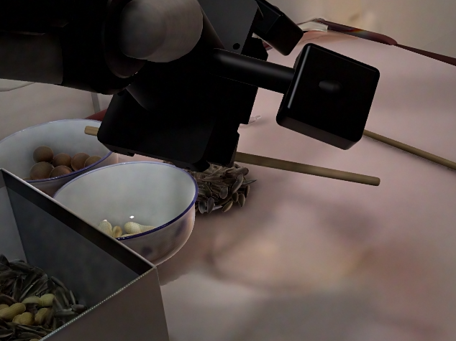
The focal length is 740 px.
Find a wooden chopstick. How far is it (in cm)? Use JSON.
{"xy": [293, 167], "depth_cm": 49.3}
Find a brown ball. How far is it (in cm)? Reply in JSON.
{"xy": [45, 151], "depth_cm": 81.0}
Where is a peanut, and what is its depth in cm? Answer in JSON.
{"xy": [9, 316], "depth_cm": 60.7}
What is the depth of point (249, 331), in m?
0.606
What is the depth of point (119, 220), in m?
0.733
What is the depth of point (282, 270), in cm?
67.3
